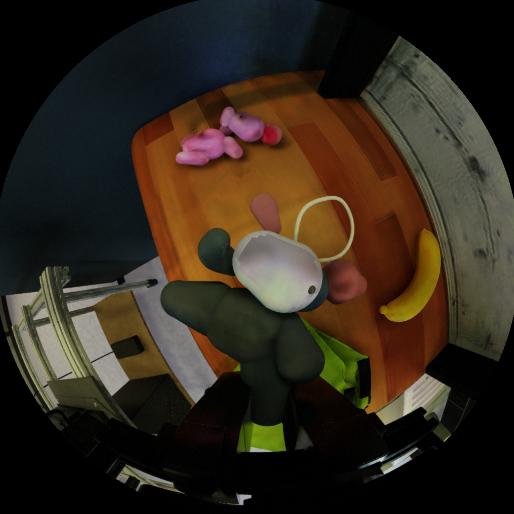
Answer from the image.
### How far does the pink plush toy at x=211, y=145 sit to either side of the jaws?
left 1.4 inches

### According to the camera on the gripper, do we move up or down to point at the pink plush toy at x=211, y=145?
up

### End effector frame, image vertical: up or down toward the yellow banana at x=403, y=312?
up

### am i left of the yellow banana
yes

